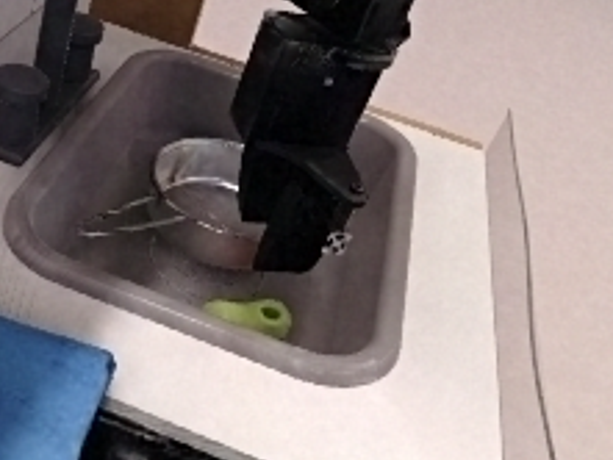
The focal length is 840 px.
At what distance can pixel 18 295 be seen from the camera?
0.32 metres

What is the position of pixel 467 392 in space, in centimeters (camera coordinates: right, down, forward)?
(6.2, 6.7, 37.2)

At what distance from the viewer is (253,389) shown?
1.070 feet

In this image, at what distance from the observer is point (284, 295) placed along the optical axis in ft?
1.54

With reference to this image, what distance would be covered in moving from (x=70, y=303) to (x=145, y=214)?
16.2 centimetres

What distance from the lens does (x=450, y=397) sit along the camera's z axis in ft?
1.20

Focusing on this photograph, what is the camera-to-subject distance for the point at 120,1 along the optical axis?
1.776ft

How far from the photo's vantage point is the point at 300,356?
34.0 centimetres

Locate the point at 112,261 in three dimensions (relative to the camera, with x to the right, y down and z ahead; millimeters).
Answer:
(-103, 17, 438)

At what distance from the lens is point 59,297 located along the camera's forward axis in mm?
326

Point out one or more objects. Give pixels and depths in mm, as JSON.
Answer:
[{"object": "silver metal pot", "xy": [195, 184], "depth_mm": 525}, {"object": "blue cloth", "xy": [1, 450], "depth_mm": 247}]

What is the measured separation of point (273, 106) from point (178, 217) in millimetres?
120

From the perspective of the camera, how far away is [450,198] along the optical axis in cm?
50.4
